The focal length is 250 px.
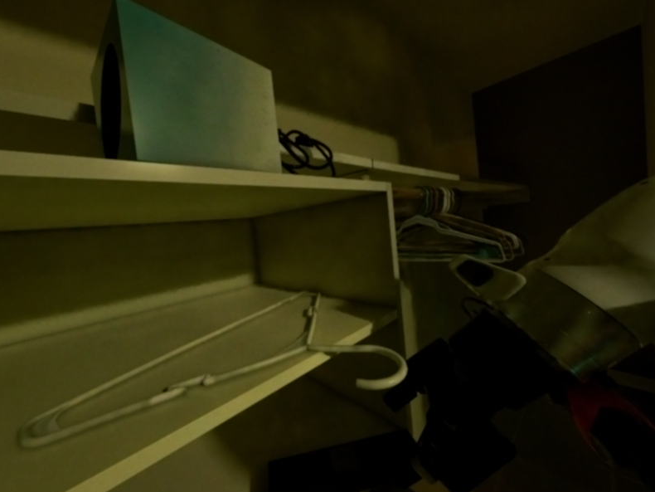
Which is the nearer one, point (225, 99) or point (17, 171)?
point (17, 171)

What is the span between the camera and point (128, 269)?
442mm

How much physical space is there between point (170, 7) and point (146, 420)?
790 millimetres

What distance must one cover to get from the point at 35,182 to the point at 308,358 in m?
0.25

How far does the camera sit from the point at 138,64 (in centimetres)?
15.4

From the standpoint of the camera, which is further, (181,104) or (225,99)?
(225,99)

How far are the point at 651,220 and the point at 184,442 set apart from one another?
364 millimetres

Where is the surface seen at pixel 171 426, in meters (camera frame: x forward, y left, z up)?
(0.170, 0.112, -0.127)

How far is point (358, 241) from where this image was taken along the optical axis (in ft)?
1.36

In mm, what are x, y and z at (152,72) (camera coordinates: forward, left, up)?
(160, 124, 121)

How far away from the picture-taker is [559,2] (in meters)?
1.25

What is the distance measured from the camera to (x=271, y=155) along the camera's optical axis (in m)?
0.24

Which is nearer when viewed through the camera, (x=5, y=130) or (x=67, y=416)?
(x=67, y=416)

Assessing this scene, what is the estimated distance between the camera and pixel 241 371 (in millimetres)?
229

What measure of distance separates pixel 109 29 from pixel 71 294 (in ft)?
1.41

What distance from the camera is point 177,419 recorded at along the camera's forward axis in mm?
177

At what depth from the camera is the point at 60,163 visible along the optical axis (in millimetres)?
124
